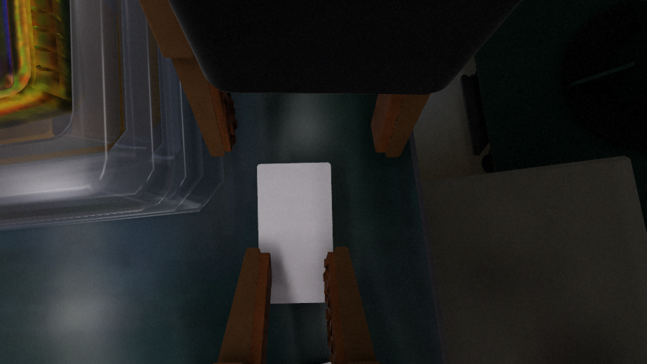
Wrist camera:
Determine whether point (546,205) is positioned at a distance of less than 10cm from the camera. no
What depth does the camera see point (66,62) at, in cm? 10.5cm
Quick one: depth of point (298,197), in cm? 11.3cm
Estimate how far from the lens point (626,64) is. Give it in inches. 22.3in
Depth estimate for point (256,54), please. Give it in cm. 2.6cm
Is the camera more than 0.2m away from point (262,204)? no
